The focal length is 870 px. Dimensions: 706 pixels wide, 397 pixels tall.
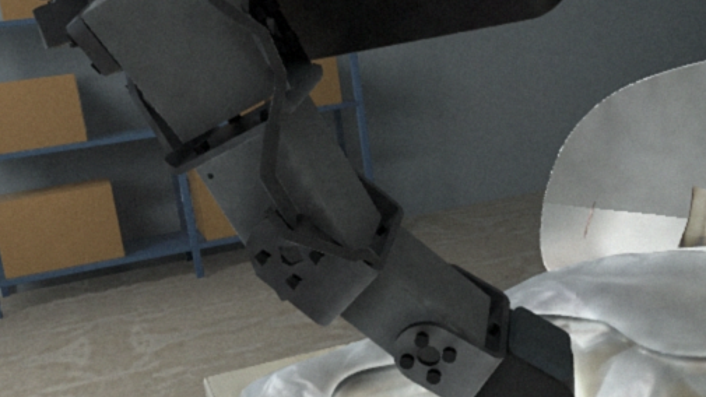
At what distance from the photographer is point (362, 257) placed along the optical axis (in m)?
0.21

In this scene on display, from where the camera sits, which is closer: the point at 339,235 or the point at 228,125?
the point at 339,235

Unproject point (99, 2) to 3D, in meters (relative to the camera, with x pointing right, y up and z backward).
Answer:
(-0.059, 0.045, -0.206)

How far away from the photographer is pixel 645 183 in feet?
1.61

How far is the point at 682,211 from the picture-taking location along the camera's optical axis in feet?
1.55

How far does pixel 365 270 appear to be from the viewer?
214 mm

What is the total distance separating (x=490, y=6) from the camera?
0.18 meters

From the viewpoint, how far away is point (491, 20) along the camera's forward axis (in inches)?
7.18

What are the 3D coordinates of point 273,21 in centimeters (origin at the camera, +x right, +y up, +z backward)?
(-2.0, 4.4, -21.8)

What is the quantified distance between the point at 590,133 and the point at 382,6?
339mm

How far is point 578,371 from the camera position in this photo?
0.32 meters

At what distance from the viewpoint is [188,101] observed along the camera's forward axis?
216 millimetres

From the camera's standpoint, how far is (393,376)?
361mm

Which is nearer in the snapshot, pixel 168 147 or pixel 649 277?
pixel 168 147

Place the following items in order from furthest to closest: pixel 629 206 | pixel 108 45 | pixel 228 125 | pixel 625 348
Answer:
pixel 629 206 > pixel 625 348 > pixel 228 125 > pixel 108 45

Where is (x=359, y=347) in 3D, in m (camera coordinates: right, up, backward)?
(0.003, -0.062, -0.359)

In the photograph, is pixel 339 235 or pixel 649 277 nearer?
pixel 339 235

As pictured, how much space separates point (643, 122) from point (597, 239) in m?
0.07

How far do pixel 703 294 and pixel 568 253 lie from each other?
205 mm

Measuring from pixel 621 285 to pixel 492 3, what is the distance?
0.17 m

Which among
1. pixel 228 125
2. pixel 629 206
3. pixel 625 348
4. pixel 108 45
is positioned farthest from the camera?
pixel 629 206

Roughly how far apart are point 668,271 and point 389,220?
0.421ft
